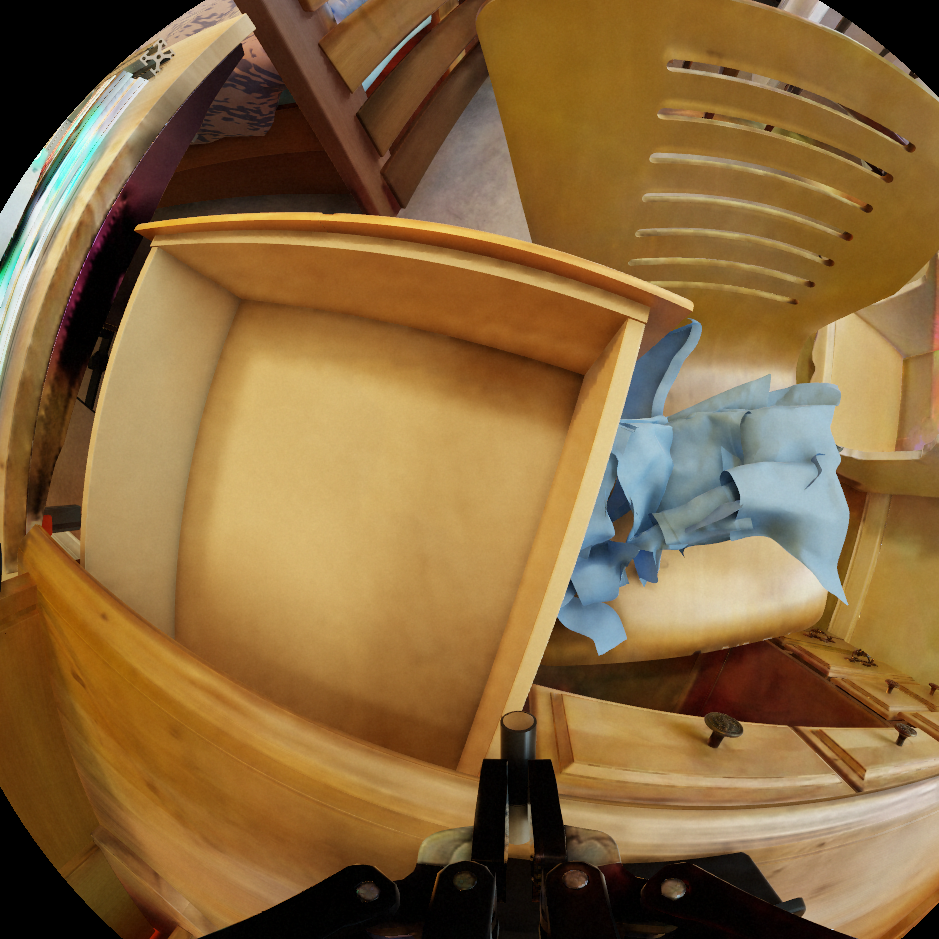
Prompt: Is the chair seen at (583, 146) located on the left relative to the gripper in this image?
Response: No.

Prompt: What side-to-side motion aligns the claw with the blue cloth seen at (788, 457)?
Response: Approximately 26.4 centimetres to the right.

Prompt: As the gripper's camera sees it, which way, up or down, to aim at the blue cloth?
Response: Up, in the camera frame.

Prompt: I need the approach-axis distance from the fingertips to the blue cloth.
Response: 23.7 centimetres more.

Prompt: Does pointing the jaws straight at the chair seen at (583, 146) require an upward or a downward shift in the gripper camera image?
Response: Direction: up.

Prompt: How far is the chair seen at (583, 146) from where the picture was taken?
Response: I'd say 18.7 centimetres.

